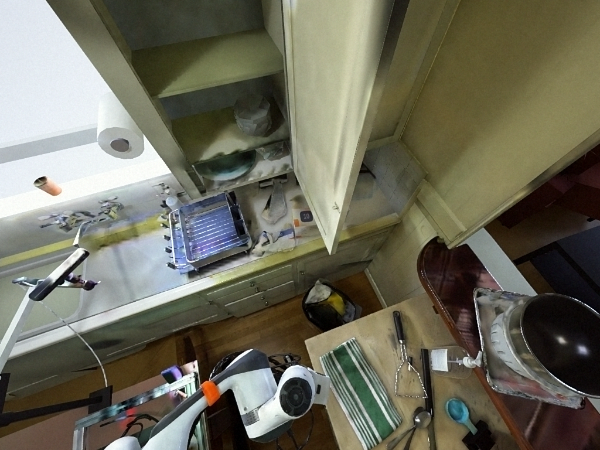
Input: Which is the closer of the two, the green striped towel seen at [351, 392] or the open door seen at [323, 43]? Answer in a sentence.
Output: Between the open door seen at [323, 43] and the green striped towel seen at [351, 392], the nearer to the camera turns out to be the open door.
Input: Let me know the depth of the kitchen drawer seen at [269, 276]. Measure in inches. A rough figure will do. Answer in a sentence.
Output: The kitchen drawer seen at [269, 276] lies at roughly 51 inches from the camera.
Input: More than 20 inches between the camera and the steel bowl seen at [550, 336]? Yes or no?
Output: Yes.
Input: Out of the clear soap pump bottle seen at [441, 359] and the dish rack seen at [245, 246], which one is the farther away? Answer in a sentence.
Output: Of the clear soap pump bottle seen at [441, 359] and the dish rack seen at [245, 246], the more distant from the viewpoint is the dish rack.
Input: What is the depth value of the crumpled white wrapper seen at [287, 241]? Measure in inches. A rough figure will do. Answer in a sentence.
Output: The camera depth at the crumpled white wrapper seen at [287, 241] is 47 inches.
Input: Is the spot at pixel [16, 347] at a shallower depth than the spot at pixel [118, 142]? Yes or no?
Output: No.
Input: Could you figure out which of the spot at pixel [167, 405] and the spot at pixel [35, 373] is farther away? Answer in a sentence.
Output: Comparing how far the spot at pixel [167, 405] and the spot at pixel [35, 373] are from the camera, the farther is the spot at pixel [35, 373].
